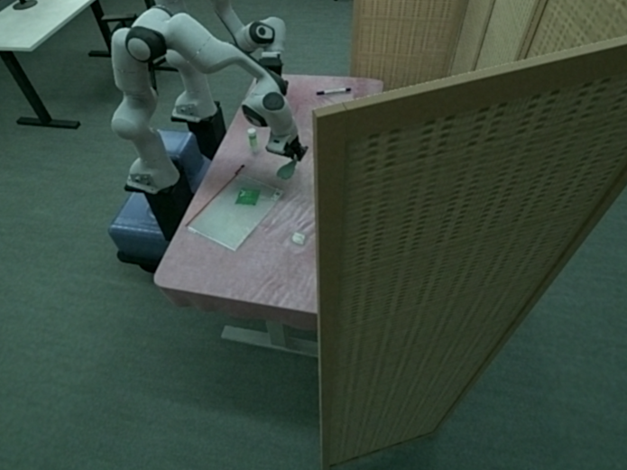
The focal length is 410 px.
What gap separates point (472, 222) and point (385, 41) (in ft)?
5.67

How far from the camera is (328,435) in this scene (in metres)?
1.27

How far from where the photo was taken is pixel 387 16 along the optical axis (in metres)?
1.97

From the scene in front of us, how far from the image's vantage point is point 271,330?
188.8 cm

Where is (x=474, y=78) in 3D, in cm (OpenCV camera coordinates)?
(15.6, -15.4, 41.5)

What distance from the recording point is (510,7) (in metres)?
1.18

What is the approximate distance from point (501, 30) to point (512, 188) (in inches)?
35.16

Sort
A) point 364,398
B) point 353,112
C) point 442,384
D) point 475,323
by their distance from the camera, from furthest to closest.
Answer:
1. point 442,384
2. point 364,398
3. point 475,323
4. point 353,112

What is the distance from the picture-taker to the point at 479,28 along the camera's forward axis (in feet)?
5.10

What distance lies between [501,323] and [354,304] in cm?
47.2

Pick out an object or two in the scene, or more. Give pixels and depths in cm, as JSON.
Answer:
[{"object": "folding screen", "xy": [415, 271], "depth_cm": 67.9}, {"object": "mesh pouch", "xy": [222, 207], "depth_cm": 159.0}]

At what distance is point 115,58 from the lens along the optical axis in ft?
4.03

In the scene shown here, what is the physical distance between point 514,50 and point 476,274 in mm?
670

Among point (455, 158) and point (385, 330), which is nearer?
point (455, 158)

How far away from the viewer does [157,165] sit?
1.57 metres

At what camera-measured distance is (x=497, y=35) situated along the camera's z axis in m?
1.28

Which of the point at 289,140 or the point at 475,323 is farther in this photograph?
the point at 289,140

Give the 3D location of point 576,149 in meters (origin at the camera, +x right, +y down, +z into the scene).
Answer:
(0.340, -0.113, 0.568)
